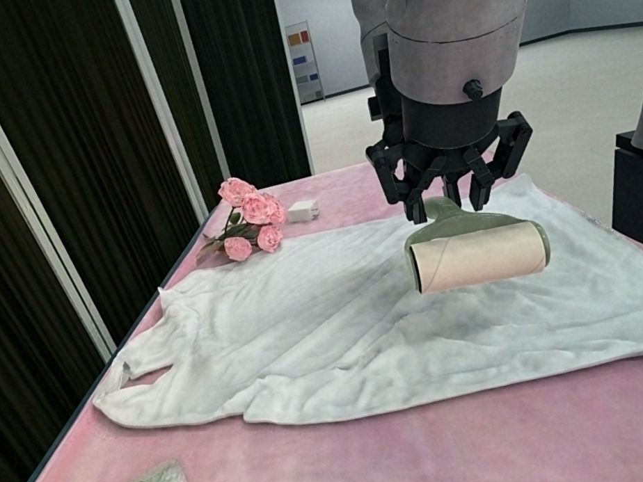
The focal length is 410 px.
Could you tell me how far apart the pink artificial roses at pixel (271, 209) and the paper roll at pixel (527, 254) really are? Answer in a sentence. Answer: Taking depth into account, the pink artificial roses at pixel (271, 209) and the paper roll at pixel (527, 254) are 47.1 centimetres apart.
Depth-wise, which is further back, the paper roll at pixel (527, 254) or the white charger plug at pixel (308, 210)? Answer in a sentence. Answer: Of the pair the paper roll at pixel (527, 254) and the white charger plug at pixel (308, 210), the one farther out is the white charger plug.
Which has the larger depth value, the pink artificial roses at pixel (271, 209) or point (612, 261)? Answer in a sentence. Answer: Depth comparison of the pink artificial roses at pixel (271, 209) and point (612, 261): the farther is the pink artificial roses at pixel (271, 209).
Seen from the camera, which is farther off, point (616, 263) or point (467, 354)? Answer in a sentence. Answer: Depth comparison of point (616, 263) and point (467, 354): the farther is point (616, 263).
